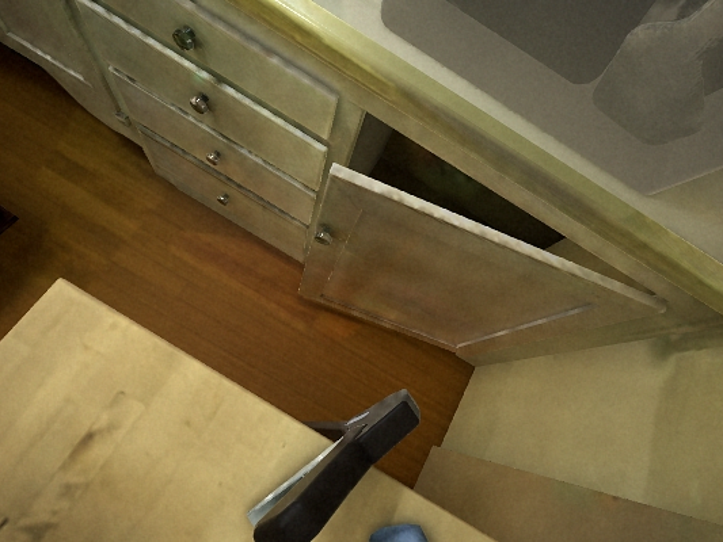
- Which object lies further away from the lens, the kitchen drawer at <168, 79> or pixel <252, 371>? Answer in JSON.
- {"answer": "pixel <252, 371>"}
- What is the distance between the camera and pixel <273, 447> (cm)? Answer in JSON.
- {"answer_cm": 35.7}
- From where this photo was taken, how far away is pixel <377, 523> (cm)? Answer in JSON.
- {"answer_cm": 35.7}
